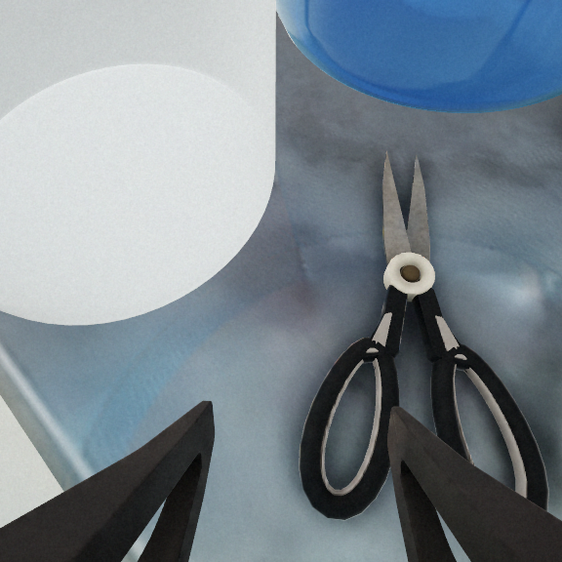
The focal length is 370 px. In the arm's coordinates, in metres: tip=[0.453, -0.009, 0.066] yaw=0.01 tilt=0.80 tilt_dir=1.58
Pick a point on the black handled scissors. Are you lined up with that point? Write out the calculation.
Black handled scissors: pixel (449, 356)
Spot straight below the gripper: (300, 429)
Error right in the picture ≈ 0.070 m
Error up in the picture ≈ 0.034 m
Picture right, in the arm's axes = (cos(yaw), sin(yaw)) = (cos(0.01), sin(0.01)) = (1.000, 0.010)
Picture up, in the arm's axes = (-sin(yaw), cos(yaw)) = (-0.010, 1.000)
Move = error right × picture right + error up × picture up = 0.070 × (1.000, 0.010) + 0.034 × (-0.010, 1.000) = (0.070, 0.035) m
Goal = tip + move = (0.453, -0.009) + (0.070, 0.035) = (0.523, 0.026) m
Length of the move = √(0.070² + 0.035²) = 0.078 m
Lined up (within 0.02 m)? 0.078 ≥ 0.02, so no
